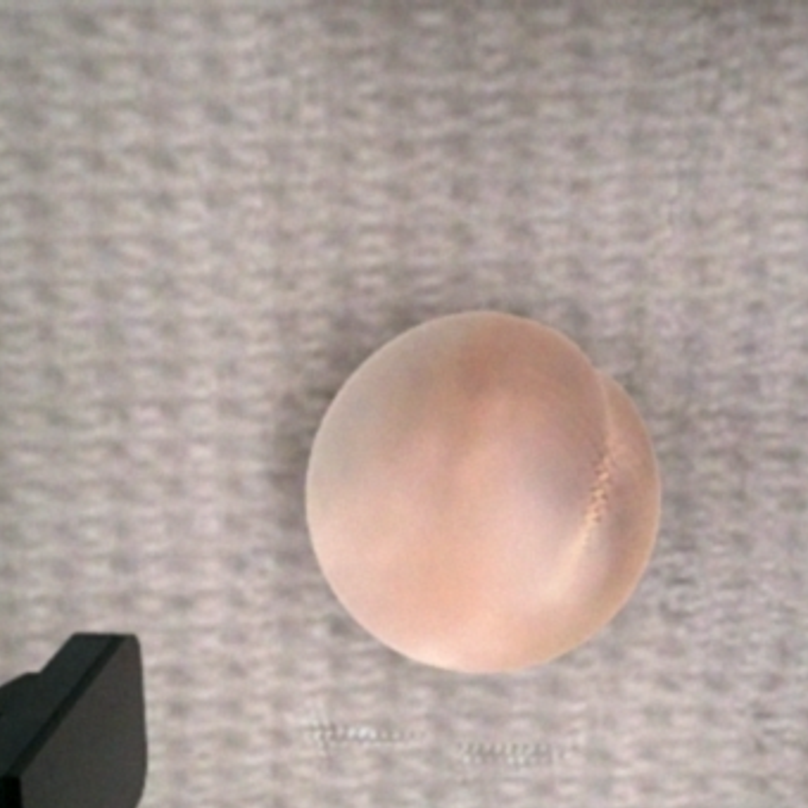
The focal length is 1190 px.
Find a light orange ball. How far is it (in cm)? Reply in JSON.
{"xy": [464, 464], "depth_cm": 18.2}
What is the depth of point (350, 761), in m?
0.257
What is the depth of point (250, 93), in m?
0.223
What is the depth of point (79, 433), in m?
0.239
